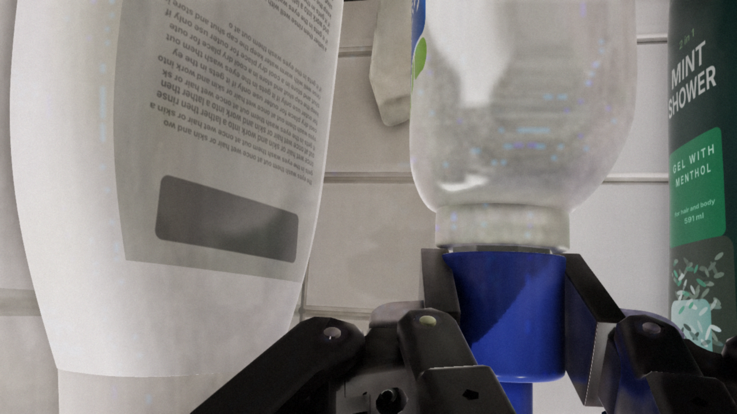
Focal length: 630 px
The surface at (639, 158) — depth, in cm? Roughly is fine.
32 cm.
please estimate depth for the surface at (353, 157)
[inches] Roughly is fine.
14 in.
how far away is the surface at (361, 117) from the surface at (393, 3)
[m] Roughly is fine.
0.07 m.
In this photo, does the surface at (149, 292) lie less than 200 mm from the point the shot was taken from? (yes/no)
Yes.
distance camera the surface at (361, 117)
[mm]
355 mm.
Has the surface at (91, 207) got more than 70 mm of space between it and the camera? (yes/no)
Yes.
